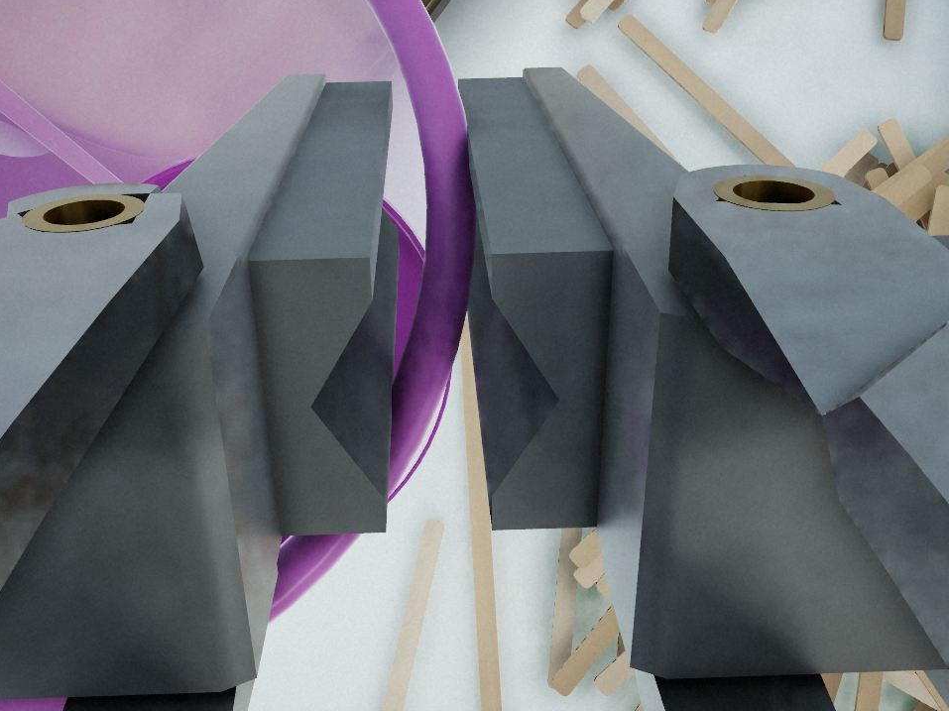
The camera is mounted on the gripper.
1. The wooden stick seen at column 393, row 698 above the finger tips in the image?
No.
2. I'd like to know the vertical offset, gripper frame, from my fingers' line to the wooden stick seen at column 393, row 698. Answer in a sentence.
Offset is 163mm down.
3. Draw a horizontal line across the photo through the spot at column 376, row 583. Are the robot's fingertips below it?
No.
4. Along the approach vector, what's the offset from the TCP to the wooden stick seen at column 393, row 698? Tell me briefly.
The wooden stick seen at column 393, row 698: 73mm.
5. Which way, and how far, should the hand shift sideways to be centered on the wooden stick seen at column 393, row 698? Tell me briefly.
9mm left, more or less.
